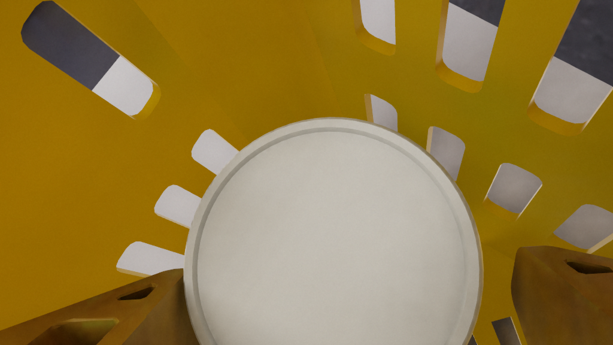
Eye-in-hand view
The z-distance from the camera to the spot at pixel (400,317) is 7.4 cm.
In this image, the depth of the spot at pixel (587,139) is roughly 6.8 cm.
The camera sees the spot at pixel (164,169) at a depth of 10.1 cm.
The camera is separated from the spot at pixel (403,99) by 9.0 cm.
The distance from the camera to the spot at pixel (214,71) is 9.9 cm.
The spot at pixel (214,71) lies at a distance from the spot at pixel (587,139) of about 7.2 cm.
The segment joining the spot at pixel (400,317) and the spot at pixel (327,143) has a length of 3.3 cm.
